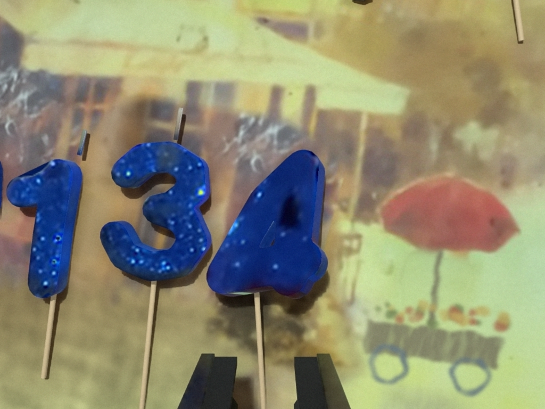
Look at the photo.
Checking: how far is the point at column 201, row 17 from my camera right now (centimetres)? Tell me briefly. About 20.1 cm.
From the blue glitter number near column 55, row 185, how far is the point at column 261, row 56 (centimetres)? Tell me briefly. About 9.4 cm apart.
How far away from the viewer does the point at column 378, row 220 sit (centimetres)? Tell me briefly. Depth: 19.6 cm.
How far off is the blue glitter number near column 55, row 185 from whoever took this picture (centimetres)? Answer in a sentence. Its depth is about 19.7 cm.
